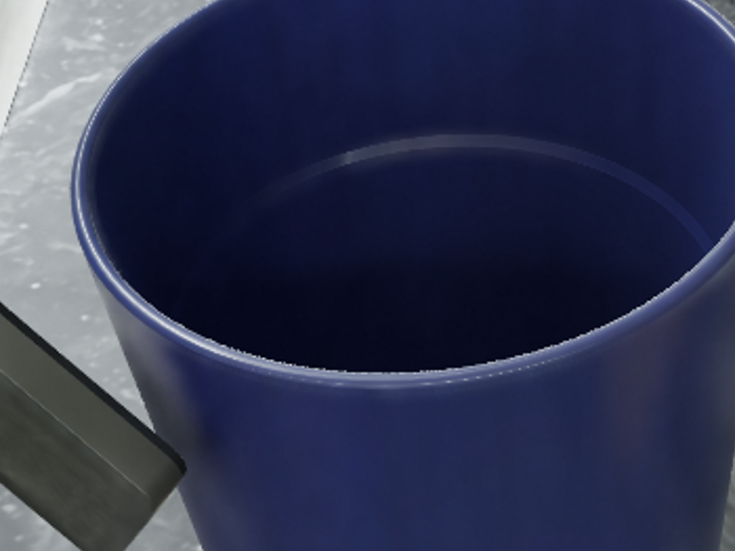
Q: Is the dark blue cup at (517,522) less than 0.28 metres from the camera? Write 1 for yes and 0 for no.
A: 1
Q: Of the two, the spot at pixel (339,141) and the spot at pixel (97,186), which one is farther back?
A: spot at pixel (339,141)
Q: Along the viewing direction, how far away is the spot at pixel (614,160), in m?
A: 0.265
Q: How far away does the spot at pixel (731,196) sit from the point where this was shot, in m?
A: 0.242
